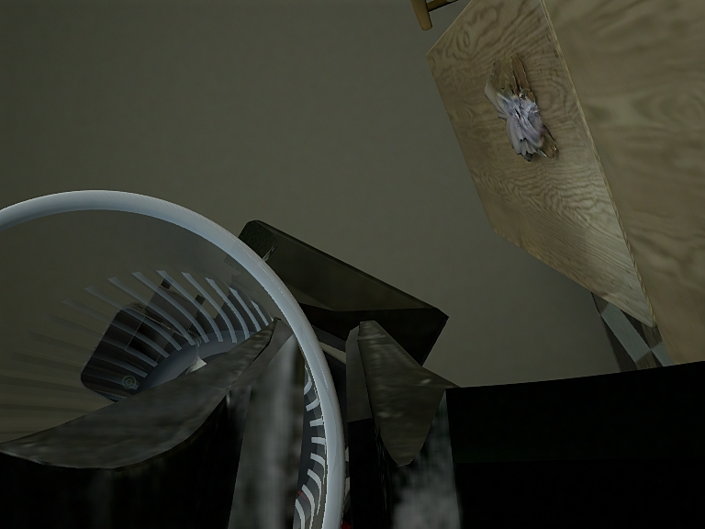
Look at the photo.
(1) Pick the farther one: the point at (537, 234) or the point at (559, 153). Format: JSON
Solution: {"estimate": "point at (537, 234)"}
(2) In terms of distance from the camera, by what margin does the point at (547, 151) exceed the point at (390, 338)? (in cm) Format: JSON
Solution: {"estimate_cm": 102.2}
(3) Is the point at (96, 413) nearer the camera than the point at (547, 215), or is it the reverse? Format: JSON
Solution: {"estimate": "point at (96, 413)"}
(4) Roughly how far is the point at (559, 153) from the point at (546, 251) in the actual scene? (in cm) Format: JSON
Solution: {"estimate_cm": 43.2}
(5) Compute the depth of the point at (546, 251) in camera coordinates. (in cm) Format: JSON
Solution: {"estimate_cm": 151.9}
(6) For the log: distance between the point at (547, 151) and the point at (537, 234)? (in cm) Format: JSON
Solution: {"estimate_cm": 45.1}
